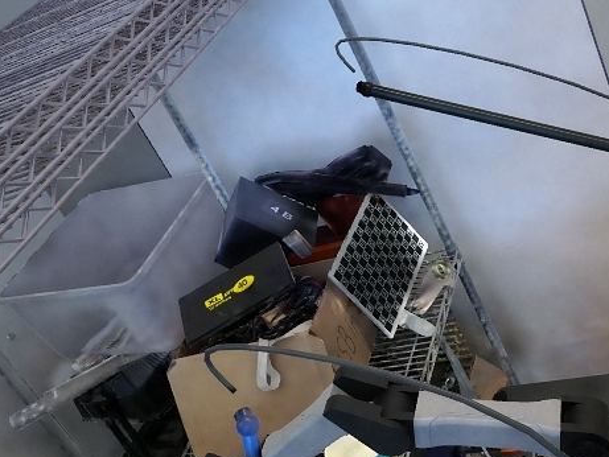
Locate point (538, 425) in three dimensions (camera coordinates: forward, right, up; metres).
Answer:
(1.159, 0.308, -0.260)

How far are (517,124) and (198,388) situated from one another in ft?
2.91

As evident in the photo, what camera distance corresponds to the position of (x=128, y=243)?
2.50 m

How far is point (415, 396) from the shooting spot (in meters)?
1.24

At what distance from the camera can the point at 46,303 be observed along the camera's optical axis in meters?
2.13

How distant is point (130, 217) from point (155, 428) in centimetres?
59.3

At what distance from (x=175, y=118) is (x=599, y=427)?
128.8 cm

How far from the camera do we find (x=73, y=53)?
120.8cm

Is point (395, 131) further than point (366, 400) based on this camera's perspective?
Yes

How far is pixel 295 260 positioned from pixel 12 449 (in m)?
0.95

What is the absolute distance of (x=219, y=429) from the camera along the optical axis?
1.82 m

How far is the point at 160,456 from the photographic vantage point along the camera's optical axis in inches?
93.98

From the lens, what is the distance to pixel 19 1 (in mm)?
2194

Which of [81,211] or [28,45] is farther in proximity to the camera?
[81,211]

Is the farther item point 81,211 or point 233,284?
point 81,211

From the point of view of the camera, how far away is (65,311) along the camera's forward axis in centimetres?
212.9

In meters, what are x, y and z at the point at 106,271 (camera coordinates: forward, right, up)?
(2.457, -0.536, -0.117)
